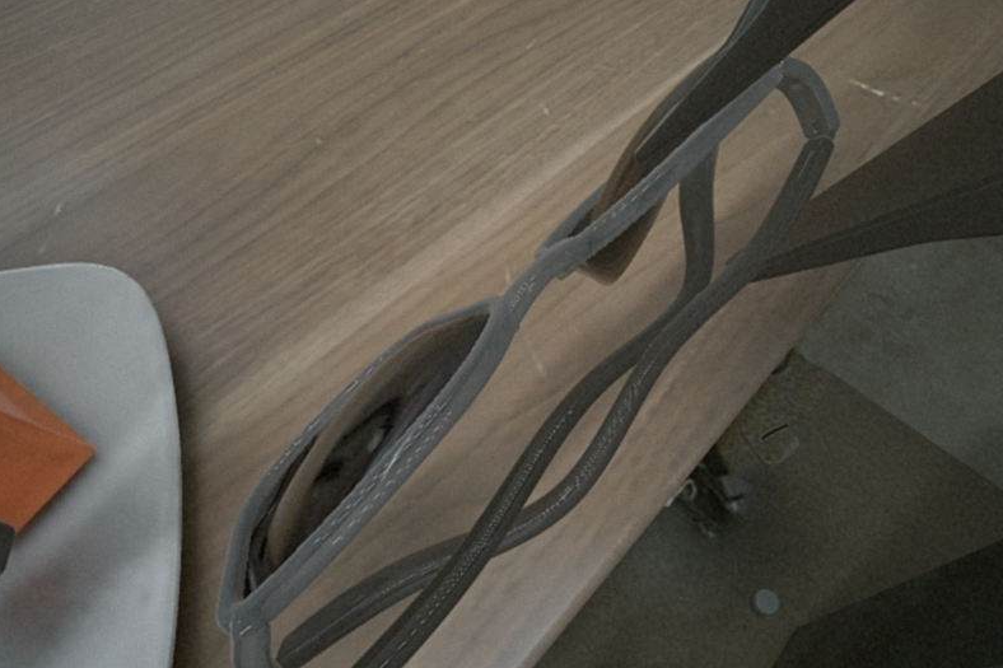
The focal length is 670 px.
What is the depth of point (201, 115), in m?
0.27
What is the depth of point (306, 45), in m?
0.30
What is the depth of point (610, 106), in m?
0.29
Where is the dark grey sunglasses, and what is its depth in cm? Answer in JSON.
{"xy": [410, 403], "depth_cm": 9.5}
